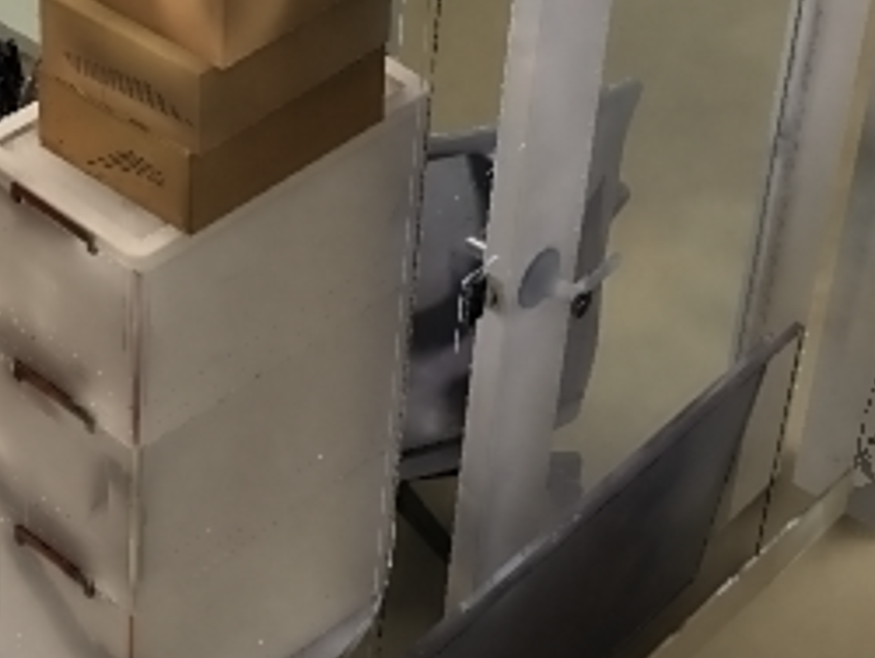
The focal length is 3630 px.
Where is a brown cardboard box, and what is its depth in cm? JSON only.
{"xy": [127, 50], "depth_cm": 393.2}
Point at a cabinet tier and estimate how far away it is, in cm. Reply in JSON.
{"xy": [134, 358], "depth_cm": 407.6}
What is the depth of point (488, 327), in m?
4.878
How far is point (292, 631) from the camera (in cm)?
465.7
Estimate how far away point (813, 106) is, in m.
5.397
